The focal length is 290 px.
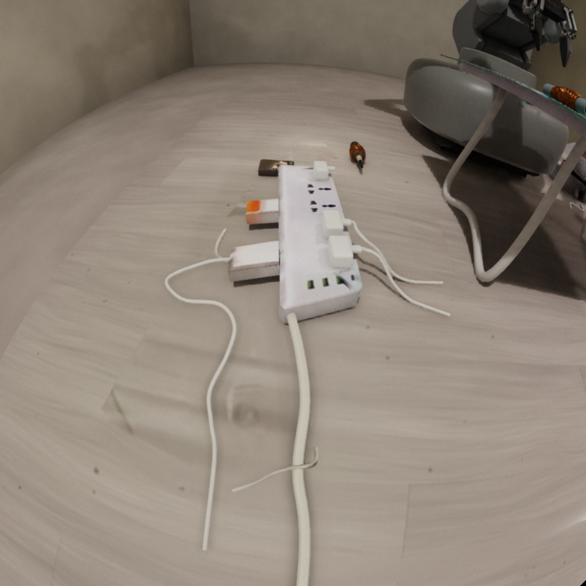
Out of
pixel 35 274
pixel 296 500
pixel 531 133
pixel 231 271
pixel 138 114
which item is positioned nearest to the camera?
pixel 296 500

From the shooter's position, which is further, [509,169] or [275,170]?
[509,169]

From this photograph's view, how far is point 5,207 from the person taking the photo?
532mm

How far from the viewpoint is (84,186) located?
56.3cm

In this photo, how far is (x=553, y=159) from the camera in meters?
0.556

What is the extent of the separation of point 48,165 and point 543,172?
1.601 meters

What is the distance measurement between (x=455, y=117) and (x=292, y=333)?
0.719 metres

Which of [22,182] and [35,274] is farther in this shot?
[22,182]

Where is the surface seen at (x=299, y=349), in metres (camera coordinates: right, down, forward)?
(0.007, 0.059, 0.300)

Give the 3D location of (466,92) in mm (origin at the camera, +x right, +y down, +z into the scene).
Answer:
(448, -501, 524)

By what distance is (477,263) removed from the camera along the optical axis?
417 millimetres

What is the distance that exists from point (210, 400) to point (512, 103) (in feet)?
2.945

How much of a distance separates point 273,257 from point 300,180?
206 millimetres

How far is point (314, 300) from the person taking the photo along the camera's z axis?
32.7 centimetres

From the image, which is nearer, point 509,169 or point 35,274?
point 35,274

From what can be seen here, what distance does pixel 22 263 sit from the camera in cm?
39.3

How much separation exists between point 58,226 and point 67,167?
37.2cm

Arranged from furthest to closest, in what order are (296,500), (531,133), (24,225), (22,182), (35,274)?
(22,182), (531,133), (24,225), (35,274), (296,500)

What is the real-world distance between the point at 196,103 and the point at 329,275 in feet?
3.664

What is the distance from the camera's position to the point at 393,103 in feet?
3.709

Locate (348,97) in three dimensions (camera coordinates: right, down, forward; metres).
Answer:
(0.266, -0.900, 1.122)

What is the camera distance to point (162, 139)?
0.728 metres

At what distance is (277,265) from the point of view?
0.361 meters
